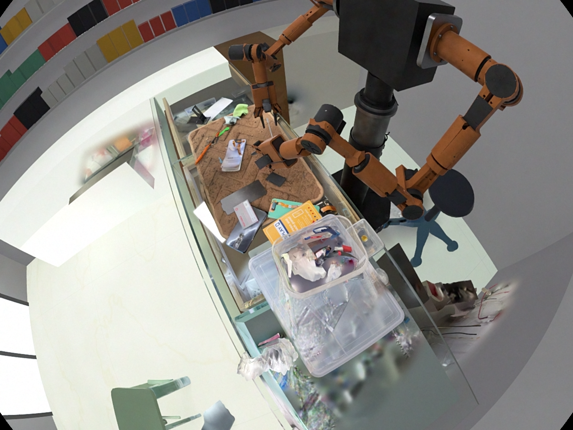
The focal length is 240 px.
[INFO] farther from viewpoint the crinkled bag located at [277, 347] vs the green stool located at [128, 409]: The green stool.
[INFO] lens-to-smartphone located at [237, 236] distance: 785 mm.
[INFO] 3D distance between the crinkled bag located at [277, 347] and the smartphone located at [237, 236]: 379 mm.
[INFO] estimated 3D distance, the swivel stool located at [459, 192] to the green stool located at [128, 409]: 2390 mm.
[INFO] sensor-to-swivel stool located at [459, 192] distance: 1207 mm.
